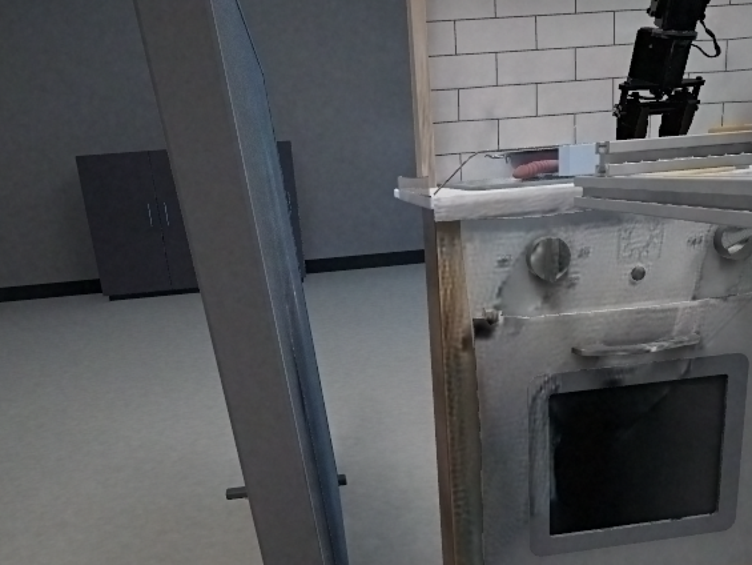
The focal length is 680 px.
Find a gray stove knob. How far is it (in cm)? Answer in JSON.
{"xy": [547, 252], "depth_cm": 60.6}
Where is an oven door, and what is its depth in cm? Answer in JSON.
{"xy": [699, 407], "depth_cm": 69.1}
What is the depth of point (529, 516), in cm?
69.8
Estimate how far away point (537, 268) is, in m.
0.613
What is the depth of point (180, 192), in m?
0.425
